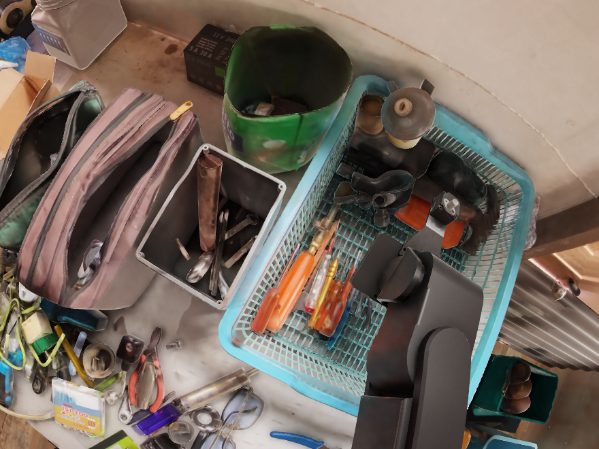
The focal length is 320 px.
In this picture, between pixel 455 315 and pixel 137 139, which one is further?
pixel 137 139

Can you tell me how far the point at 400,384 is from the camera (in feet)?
0.639

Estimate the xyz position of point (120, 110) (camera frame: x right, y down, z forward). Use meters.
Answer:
(-0.202, -0.128, 0.310)

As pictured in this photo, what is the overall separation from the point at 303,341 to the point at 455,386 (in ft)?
0.871

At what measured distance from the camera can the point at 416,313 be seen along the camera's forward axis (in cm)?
20.9

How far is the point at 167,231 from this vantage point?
0.334 m

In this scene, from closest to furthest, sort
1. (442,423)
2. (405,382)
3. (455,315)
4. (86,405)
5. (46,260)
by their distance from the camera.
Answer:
(442,423)
(405,382)
(455,315)
(46,260)
(86,405)

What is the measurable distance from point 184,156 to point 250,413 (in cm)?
34.5

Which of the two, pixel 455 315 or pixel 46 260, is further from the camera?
pixel 46 260

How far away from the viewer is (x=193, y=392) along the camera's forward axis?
0.369 metres

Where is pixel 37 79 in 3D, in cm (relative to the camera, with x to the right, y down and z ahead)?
(-41.6, -22.8, 35.7)

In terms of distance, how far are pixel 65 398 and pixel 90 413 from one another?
0.135 feet

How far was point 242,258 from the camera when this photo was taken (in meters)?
0.435

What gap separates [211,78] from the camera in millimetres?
456

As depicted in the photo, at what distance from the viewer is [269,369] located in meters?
0.310

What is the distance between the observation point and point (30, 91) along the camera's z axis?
38.2 cm

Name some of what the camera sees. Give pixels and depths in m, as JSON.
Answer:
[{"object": "metal tweezers", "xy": [218, 258], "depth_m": 0.419}, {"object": "light blue plastic basket", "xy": [335, 137], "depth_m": 0.382}]

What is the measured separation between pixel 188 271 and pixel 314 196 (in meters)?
0.196
